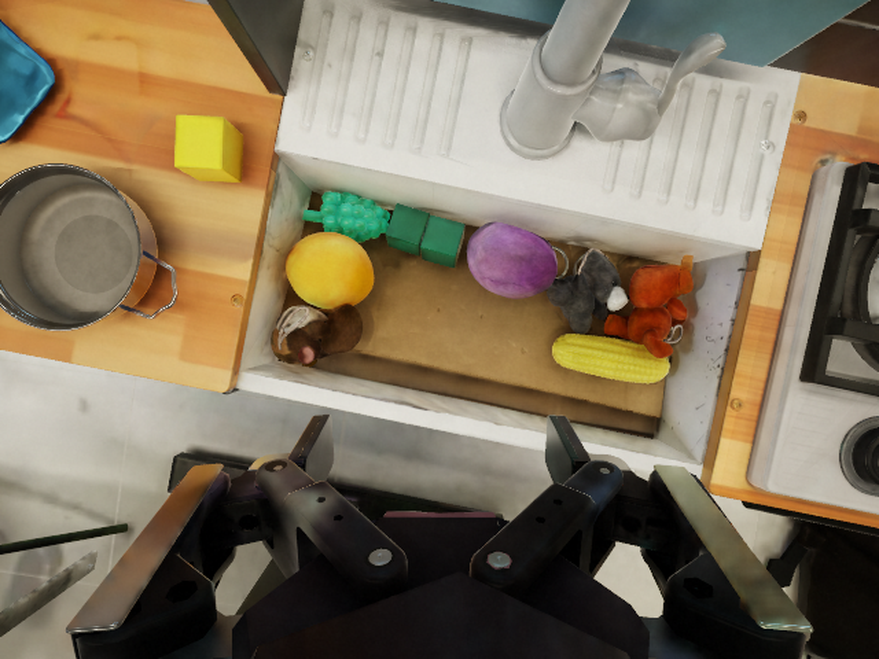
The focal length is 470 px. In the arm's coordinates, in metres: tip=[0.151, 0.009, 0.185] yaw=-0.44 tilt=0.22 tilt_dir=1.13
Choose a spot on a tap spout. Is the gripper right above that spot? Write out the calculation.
Tap spout: at (572, 41)
Spot straight below the gripper: (439, 372)
Error right in the image ≈ 0.057 m
Error up in the image ≈ 0.163 m
Image right, in the arm's axes = (cos(yaw), sin(yaw)) = (cos(-0.44), sin(-0.44)) = (0.905, -0.426)
Image up, in the arm's axes = (-sin(yaw), cos(yaw)) = (0.426, 0.905)
Move = error right × image right + error up × image up = 0.057 × (0.905, -0.426) + 0.163 × (0.426, 0.905) = (0.121, 0.123) m
New position = tip + move = (0.151, 0.009) + (0.121, 0.123) = (0.272, 0.132) m
Length of the move = √(0.121² + 0.123²) = 0.173 m
Lined up (within 0.02 m)? 0.173 ≥ 0.02, so no
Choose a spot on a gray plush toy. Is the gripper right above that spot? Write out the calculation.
Gray plush toy: at (577, 306)
Spot straight below the gripper: (439, 372)
Error right in the image ≈ 0.111 m
Error up in the image ≈ 0.055 m
Image right, in the arm's axes = (cos(yaw), sin(yaw)) = (cos(-0.44), sin(-0.44)) = (0.905, -0.426)
Image up, in the arm's axes = (-sin(yaw), cos(yaw)) = (0.426, 0.905)
Move = error right × image right + error up × image up = 0.111 × (0.905, -0.426) + 0.055 × (0.426, 0.905) = (0.124, 0.002) m
New position = tip + move = (0.151, 0.009) + (0.124, 0.002) = (0.275, 0.011) m
Length of the move = √(0.124² + 0.002²) = 0.124 m
Lined up (within 0.02 m)? 0.124 ≥ 0.02, so no
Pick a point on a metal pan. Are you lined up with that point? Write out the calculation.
Metal pan: at (55, 245)
Spot straight below the gripper: (439, 372)
Error right in the image ≈ -0.251 m
Error up in the image ≈ 0.095 m
Image right, in the arm's axes = (cos(yaw), sin(yaw)) = (cos(-0.44), sin(-0.44)) = (0.905, -0.426)
Image up, in the arm's axes = (-sin(yaw), cos(yaw)) = (0.426, 0.905)
Move = error right × image right + error up × image up = -0.251 × (0.905, -0.426) + 0.095 × (0.426, 0.905) = (-0.187, 0.193) m
New position = tip + move = (0.151, 0.009) + (-0.187, 0.193) = (-0.036, 0.202) m
Length of the move = √((-0.187)² + 0.193²) = 0.269 m
Lined up (within 0.02 m)? 0.269 ≥ 0.02, so no
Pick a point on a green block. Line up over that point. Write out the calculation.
Green block: at (444, 251)
Spot straight below the gripper: (439, 372)
Error right in the image ≈ 0.004 m
Error up in the image ≈ 0.099 m
Image right, in the arm's axes = (cos(yaw), sin(yaw)) = (cos(-0.44), sin(-0.44)) = (0.905, -0.426)
Image up, in the arm's axes = (-sin(yaw), cos(yaw)) = (0.426, 0.905)
Move = error right × image right + error up × image up = 0.004 × (0.905, -0.426) + 0.099 × (0.426, 0.905) = (0.046, 0.088) m
New position = tip + move = (0.151, 0.009) + (0.046, 0.088) = (0.197, 0.097) m
Length of the move = √(0.046² + 0.088²) = 0.099 m
Lined up to begin with (within 0.02 m)? 0.099 ≥ 0.02, so no
